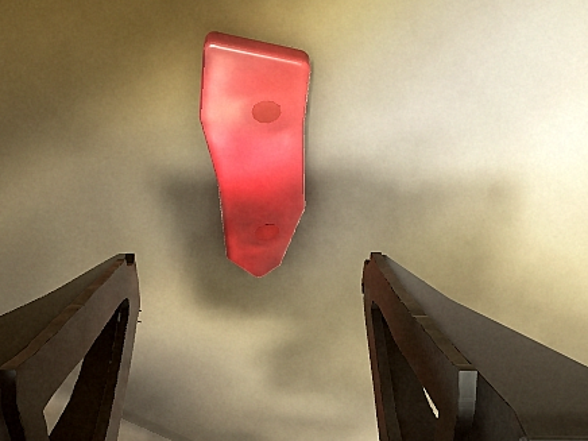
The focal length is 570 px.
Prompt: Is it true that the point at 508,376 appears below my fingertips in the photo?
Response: yes

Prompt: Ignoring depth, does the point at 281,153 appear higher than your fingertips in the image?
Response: yes

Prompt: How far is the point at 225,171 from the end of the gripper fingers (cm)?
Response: 3.4

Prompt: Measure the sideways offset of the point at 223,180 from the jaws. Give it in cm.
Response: left 0.9

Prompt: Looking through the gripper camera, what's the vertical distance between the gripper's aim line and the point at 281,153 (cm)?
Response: up 2.0

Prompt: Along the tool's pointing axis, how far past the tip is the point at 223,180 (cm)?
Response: 3.1

